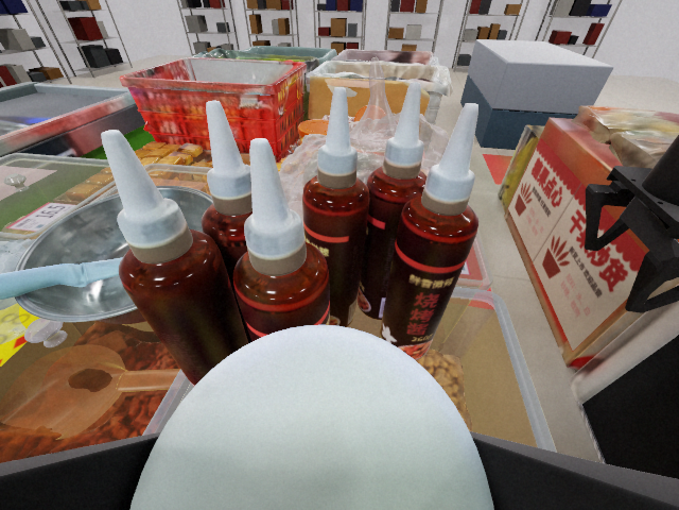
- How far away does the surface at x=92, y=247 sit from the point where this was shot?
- 342 mm
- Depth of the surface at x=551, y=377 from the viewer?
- 1263 mm
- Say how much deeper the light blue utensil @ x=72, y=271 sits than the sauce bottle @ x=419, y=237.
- 93 mm
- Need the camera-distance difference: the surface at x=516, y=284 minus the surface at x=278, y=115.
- 856 mm
